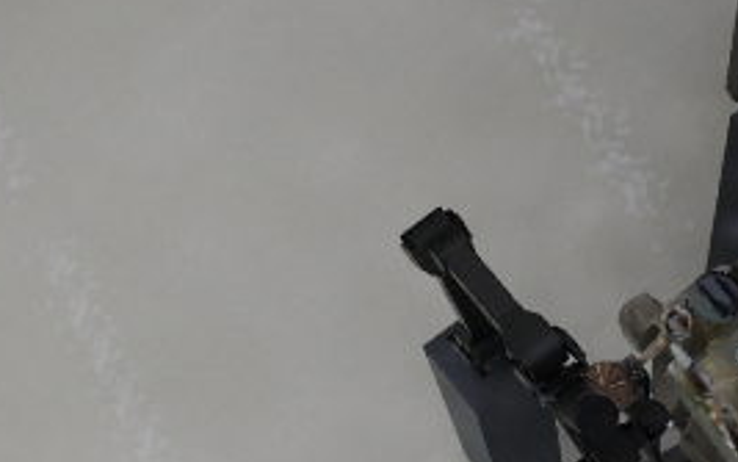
What distance separates the surface at [736, 250] from the camera?
a: 2.9 feet b: 5.3 feet c: 9.7 feet
=> c
Can you tell how far the surface at [490, 383] is from the camera?
a: 8.0 feet b: 16.0 feet c: 31.6 feet
=> a
How far does the surface at [728, 316] lie from the point of view of this shot?
a: 7.1 feet b: 73.2 feet c: 33.7 feet d: 15.5 feet
=> a
Distance of the surface at [653, 452] from the lens?
a: 15.7 feet b: 10.3 feet c: 23.9 feet d: 6.7 feet
=> d
camera distance: the surface at [697, 452] less than the surface at [681, 322]?
a: Yes b: No
=> b
So how far is the surface at [490, 383] from the surface at [728, 316]?
a: 0.8 feet b: 1.4 feet
=> b
what depth is the surface at [490, 336] at
a: 2.3 feet b: 13.7 feet c: 4.1 feet d: 7.5 feet
=> d
How far is the surface at [697, 452] located from the surface at [681, 322]?
a: 0.8 feet b: 2.8 feet c: 1.5 feet
=> c
